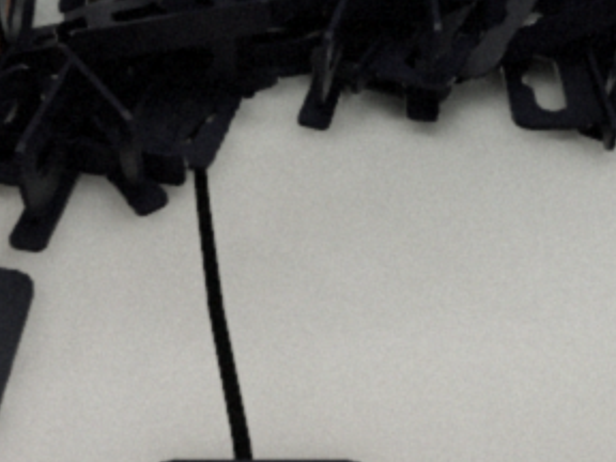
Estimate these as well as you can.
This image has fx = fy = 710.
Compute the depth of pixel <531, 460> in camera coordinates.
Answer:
14.1 centimeters
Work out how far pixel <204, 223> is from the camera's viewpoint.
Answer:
17.0 centimeters
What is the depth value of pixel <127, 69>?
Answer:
19.9 centimeters
